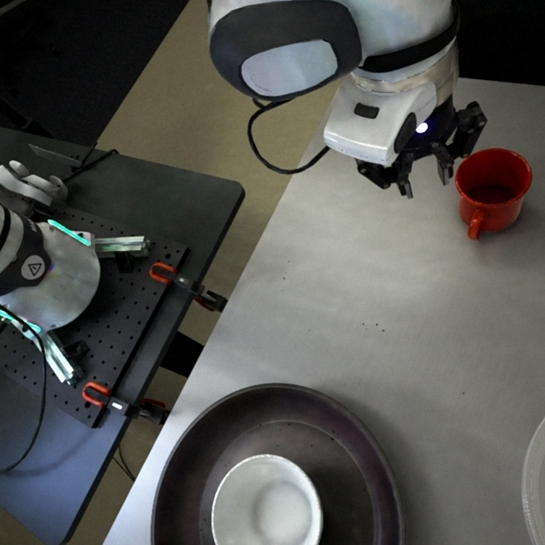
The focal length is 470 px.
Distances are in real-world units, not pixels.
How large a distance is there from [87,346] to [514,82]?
856 millimetres

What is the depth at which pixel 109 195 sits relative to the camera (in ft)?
2.886

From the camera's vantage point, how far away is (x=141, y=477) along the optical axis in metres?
0.682

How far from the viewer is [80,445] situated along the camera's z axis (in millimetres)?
690

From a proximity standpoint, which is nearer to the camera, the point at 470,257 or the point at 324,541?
the point at 324,541

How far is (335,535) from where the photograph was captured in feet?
1.865

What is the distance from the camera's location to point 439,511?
548 mm

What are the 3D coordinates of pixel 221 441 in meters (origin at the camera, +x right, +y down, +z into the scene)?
(-0.071, 0.236, 0.659)

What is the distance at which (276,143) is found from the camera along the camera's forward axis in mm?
2083

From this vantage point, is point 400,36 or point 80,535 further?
point 80,535

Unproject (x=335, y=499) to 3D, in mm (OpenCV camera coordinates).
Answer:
(78, 281, 585)

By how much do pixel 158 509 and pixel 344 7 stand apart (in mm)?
591

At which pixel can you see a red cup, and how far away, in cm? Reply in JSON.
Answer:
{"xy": [499, 176], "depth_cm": 66.5}

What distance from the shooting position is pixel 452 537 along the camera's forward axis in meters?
0.534

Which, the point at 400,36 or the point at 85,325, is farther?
the point at 85,325

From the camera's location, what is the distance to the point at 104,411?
697 millimetres

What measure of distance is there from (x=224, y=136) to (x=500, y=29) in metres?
1.580

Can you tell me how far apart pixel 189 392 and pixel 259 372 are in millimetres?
114
